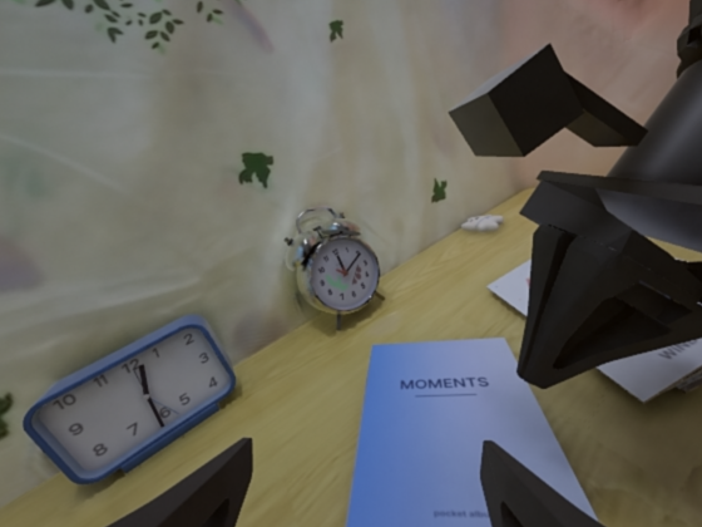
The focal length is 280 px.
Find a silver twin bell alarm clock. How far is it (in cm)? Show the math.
Position in the image: (345, 266)
Edges: (303, 210), (358, 309)
Size in the image = sqrt((358 - 303)**2 + (309 - 210)**2) = 113 px
Physical size ~ 15.2 cm
Distance = focal length * physical size / size in the image = 280 * 15.2 / 113 = 37.7 cm
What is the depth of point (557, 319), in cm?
12.6
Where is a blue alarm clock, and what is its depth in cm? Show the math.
Position in the image: (67, 420)
Edges: (106, 356), (157, 451)
Size in the image = sqrt((157 - 106)**2 + (451 - 356)**2) = 108 px
Physical size ~ 10.7 cm
Distance = focal length * physical size / size in the image = 280 * 10.7 / 108 = 27.7 cm
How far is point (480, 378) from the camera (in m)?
0.214
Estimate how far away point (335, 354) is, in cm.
33.4
